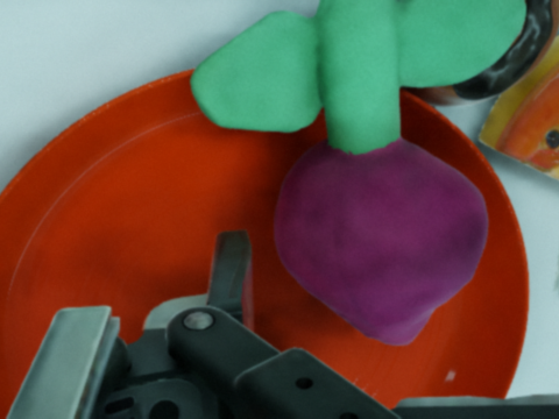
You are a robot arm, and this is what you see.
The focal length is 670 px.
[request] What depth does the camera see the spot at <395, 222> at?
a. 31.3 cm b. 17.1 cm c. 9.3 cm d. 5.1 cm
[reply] b. 17.1 cm
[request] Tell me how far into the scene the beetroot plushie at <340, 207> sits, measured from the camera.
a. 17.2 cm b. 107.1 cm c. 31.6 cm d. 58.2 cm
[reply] a. 17.2 cm
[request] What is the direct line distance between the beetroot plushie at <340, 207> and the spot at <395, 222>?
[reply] 1.4 cm
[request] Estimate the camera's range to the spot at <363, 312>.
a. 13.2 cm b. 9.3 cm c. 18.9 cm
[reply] c. 18.9 cm
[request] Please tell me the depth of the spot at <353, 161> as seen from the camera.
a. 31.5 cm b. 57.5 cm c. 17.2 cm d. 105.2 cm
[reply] c. 17.2 cm
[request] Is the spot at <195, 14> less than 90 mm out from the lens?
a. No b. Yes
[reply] a. No
